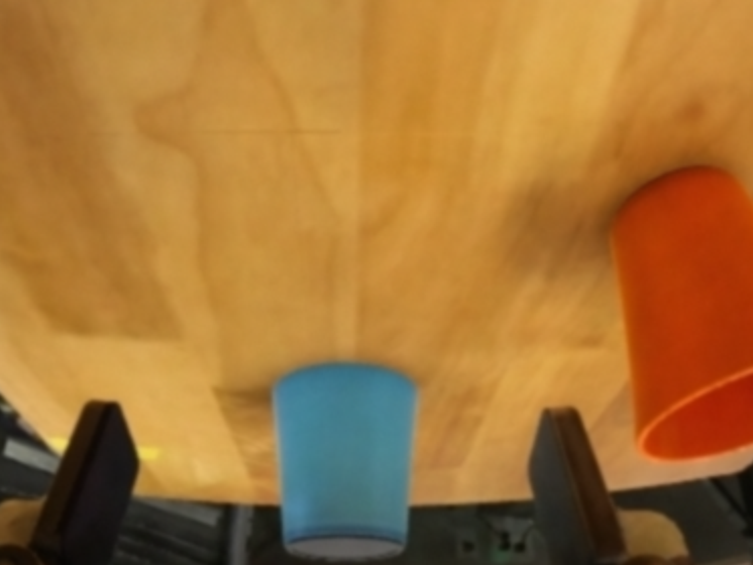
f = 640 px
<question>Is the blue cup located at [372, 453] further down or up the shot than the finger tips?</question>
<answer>down</answer>
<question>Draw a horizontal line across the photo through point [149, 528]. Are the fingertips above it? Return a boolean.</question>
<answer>true</answer>
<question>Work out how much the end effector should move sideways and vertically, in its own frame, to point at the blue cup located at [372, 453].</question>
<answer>right 1.2 cm, down 13.0 cm</answer>
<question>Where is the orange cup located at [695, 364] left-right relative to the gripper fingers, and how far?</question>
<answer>right 10.0 cm</answer>
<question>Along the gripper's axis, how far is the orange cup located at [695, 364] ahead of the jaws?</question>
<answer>about 1.8 cm</answer>
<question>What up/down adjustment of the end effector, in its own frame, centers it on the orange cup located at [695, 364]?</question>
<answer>down 1.2 cm</answer>
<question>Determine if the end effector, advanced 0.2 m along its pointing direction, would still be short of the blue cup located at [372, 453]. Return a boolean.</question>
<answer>false</answer>
